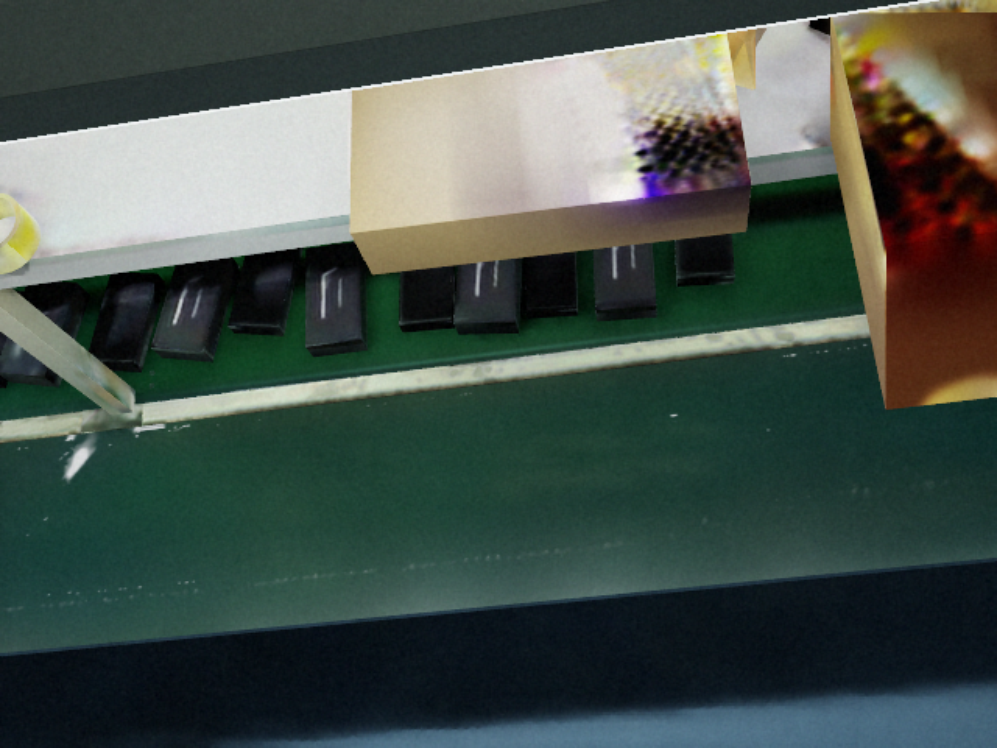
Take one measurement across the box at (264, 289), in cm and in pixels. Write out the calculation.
Actual span ~ 9.1 cm
Edge pixels: (238, 284), (292, 296)
Span in the image = sqrt((292 - 238)**2 + (296 - 284)**2) = 55 px
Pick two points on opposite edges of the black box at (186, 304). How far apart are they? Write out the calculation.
Actual span ~ 10.0 cm
Edge pixels: (165, 298), (225, 315)
Span in the image = sqrt((225 - 165)**2 + (315 - 298)**2) = 62 px
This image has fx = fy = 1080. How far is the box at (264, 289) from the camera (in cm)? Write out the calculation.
Distance from the camera = focal length * actual span / span in the image = 1080 * 9.1 / 55 = 178.7 cm
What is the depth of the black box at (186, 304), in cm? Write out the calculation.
Distance from the camera = focal length * actual span / span in the image = 1080 * 10.0 / 62 = 174.2 cm
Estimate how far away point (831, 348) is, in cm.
156.7
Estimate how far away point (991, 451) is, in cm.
147.3
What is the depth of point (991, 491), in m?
1.45
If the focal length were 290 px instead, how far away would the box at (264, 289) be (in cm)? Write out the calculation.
Distance from the camera = focal length * actual span / span in the image = 290 * 9.1 / 55 = 48.0 cm
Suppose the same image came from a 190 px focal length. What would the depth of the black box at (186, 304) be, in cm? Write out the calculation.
Distance from the camera = focal length * actual span / span in the image = 190 * 10.0 / 62 = 30.6 cm
